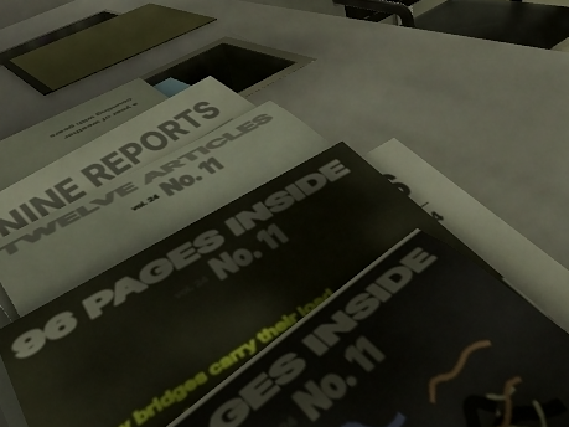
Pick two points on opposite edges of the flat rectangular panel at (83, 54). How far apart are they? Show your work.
True span ≈ 28.9 cm
Endpoints: (22, 79), (188, 12)
Span in pixels = √((188 - 22)² + (79 - 12)²) = 179 px
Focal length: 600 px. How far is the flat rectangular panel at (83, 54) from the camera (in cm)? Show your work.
Depth = focal length × true span / span in pixels = 600 × 28.9 / 179 = 96.9 cm
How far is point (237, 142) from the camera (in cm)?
37.5
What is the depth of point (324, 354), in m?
0.239
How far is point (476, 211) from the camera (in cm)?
30.2
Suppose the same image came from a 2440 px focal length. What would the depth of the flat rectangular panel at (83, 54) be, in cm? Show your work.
Depth = focal length × true span / span in pixels = 2440 × 28.9 / 179 = 393.9 cm
